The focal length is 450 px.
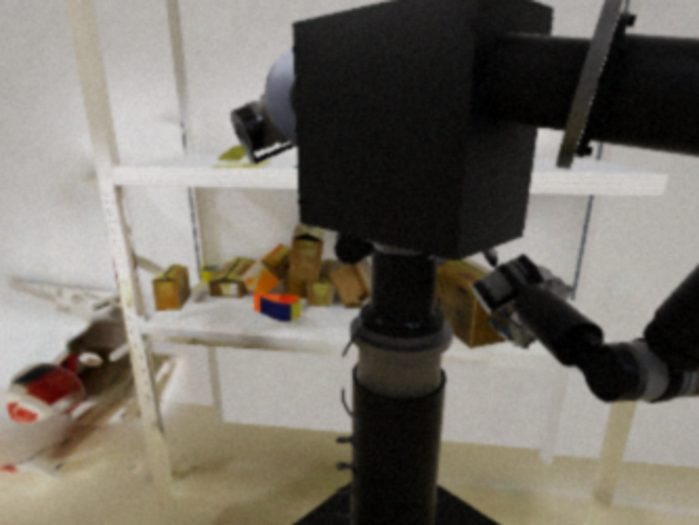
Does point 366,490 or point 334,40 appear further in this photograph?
point 366,490

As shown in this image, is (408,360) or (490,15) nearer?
(490,15)

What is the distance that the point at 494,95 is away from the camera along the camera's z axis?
0.49 metres

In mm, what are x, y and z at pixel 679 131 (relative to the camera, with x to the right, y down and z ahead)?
(305, -121, 427)

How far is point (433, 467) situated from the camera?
747mm

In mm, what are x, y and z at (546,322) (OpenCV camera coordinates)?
(283, 86, 649)

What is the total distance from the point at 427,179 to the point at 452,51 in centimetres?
13.3

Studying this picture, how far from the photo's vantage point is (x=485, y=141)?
512 mm

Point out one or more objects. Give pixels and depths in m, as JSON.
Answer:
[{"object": "small brown box", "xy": [225, 288], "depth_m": 1.622}]

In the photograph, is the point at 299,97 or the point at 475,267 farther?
the point at 475,267

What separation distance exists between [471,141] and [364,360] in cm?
37.1

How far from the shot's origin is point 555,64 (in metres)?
0.46

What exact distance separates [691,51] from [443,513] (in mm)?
1081

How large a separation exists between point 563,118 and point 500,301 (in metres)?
0.38

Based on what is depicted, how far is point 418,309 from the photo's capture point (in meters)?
0.67

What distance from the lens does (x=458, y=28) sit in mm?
466

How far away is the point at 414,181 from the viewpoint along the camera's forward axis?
0.54 m

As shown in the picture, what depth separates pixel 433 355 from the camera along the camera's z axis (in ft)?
2.17
